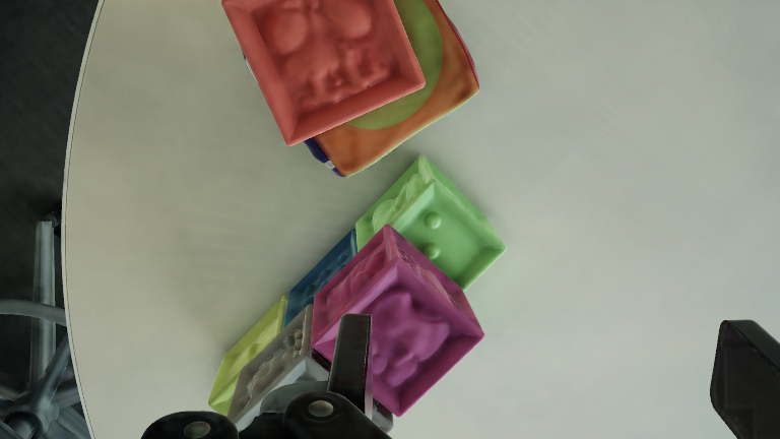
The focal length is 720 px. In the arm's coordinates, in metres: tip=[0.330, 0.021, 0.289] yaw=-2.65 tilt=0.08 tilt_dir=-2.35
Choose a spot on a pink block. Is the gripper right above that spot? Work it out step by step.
Pink block: at (435, 315)
Where the gripper would land: (424, 153)
Offset right in the picture ≈ -0.006 m
Offset up in the picture ≈ -0.050 m
Picture right, in the arm's axes = (cos(yaw), sin(yaw)) = (cos(-2.65), sin(-2.65)) = (-0.882, -0.472)
Picture up, in the arm's axes = (-sin(yaw), cos(yaw)) = (0.472, -0.882)
Move = offset right × picture right + offset up × picture up = -0.006 × (-0.882, -0.472) + (-0.050) × (0.472, -0.882) = (-0.018, 0.047) m
New position = tip + move = (0.330, 0.021) + (-0.018, 0.047) = (0.312, 0.068) m
Distance to move = √((-0.018)² + 0.047²) = 0.050 m
Lined up (within 0.02 m)? 0.050 ≥ 0.02, so no
